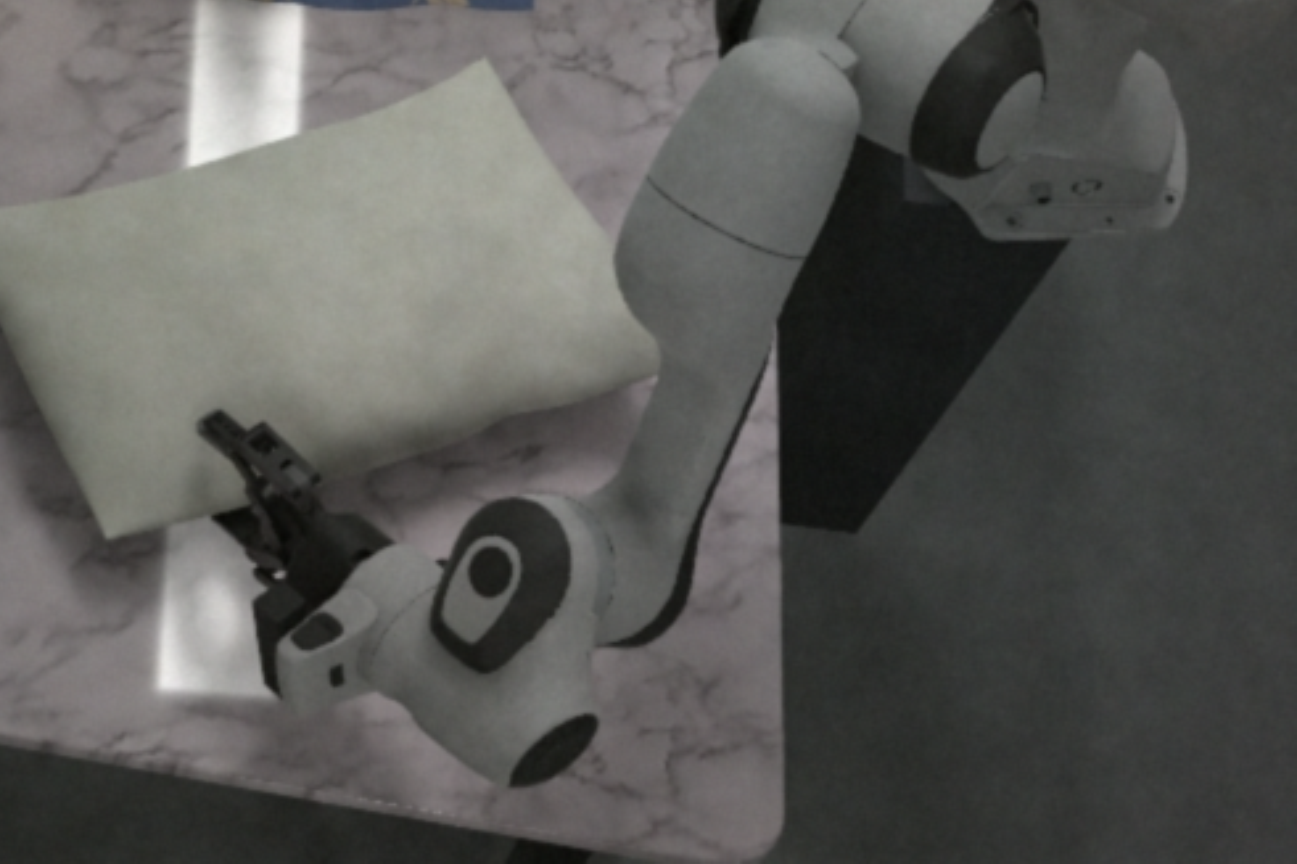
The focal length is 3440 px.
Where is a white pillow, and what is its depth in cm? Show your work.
Pixel: (151, 289)
Opposite edges: (24, 377), (594, 218)
Size in the image = sqrt((594 - 24)^2 + (377 - 218)^2) = 592 px
Actual size ≈ 42.1 cm
Depth = focal length * actual size / size in the image = 3440 * 42.1 / 592 = 244.6 cm
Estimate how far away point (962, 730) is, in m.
3.245
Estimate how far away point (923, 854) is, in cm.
318.2
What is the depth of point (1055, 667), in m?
3.292
